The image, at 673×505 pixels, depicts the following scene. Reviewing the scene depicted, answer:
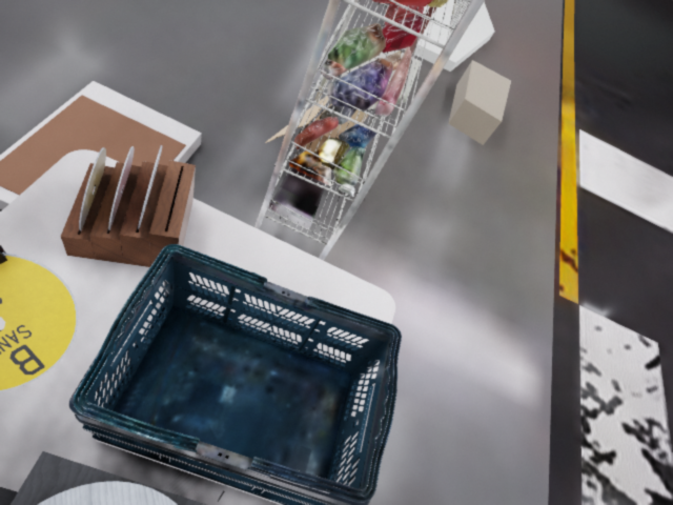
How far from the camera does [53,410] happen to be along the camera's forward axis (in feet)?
1.754

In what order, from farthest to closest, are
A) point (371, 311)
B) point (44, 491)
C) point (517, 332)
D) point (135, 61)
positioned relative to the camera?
point (135, 61)
point (517, 332)
point (371, 311)
point (44, 491)

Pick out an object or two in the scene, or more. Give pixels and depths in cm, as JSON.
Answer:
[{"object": "snack packet", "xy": [371, 38], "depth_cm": 125.2}, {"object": "dark plastic crate", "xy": [269, 407], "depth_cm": 60.8}, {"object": "wire rack", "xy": [466, 22], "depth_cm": 86.7}]

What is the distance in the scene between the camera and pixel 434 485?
4.498ft

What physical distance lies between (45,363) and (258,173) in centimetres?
148.5

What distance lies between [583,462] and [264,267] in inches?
58.30

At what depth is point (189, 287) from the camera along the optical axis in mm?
584

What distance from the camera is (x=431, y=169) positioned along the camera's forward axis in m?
2.154

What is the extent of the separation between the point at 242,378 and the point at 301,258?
22.8cm

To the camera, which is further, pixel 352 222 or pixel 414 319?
pixel 352 222

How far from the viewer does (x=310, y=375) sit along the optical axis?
650mm

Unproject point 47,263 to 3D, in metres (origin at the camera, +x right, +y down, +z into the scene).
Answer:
(-0.406, 0.016, 0.625)

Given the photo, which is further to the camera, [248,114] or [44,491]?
[248,114]

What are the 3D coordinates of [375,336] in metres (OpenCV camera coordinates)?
(0.050, 0.105, 0.559)

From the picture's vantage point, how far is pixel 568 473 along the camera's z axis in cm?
152.8

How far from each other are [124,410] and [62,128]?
137.5 centimetres

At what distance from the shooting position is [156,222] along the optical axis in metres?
0.606

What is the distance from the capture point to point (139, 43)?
1.999m
